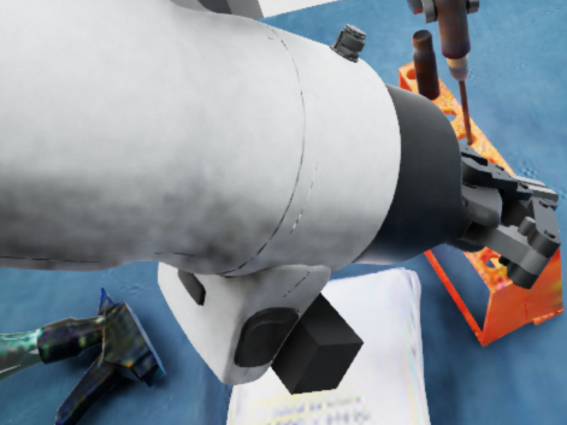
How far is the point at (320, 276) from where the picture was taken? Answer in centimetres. 25.7 centimetres.
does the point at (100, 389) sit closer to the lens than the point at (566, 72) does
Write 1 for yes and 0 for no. 1
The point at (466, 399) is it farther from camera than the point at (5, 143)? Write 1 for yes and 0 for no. 1
